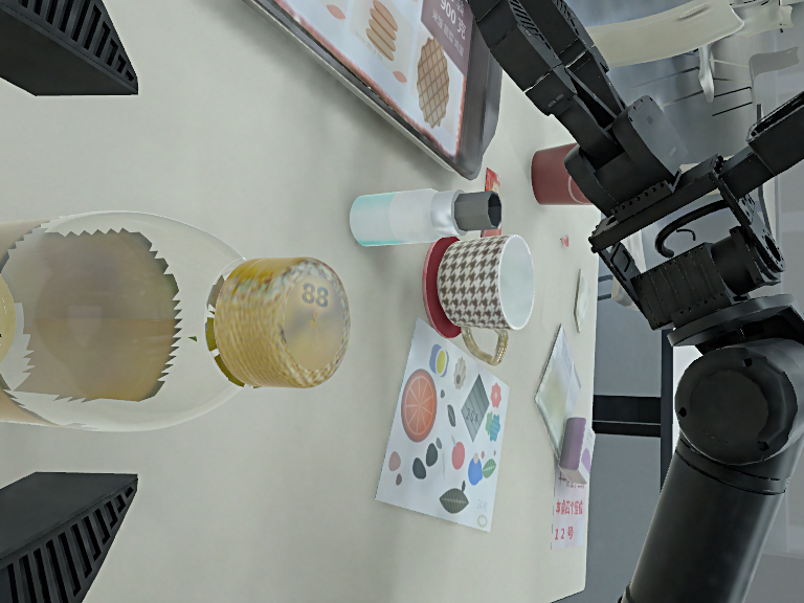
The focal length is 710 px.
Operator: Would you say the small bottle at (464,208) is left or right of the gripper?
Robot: right
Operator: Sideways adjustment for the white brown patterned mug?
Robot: right by 12 centimeters
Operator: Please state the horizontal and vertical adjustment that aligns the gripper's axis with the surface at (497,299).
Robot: right by 13 centimeters and down by 1 centimeter
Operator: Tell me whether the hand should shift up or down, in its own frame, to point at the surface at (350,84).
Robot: up
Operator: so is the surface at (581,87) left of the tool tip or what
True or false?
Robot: false
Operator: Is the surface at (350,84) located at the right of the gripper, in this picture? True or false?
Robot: true
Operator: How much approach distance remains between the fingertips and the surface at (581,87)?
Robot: 29 centimeters
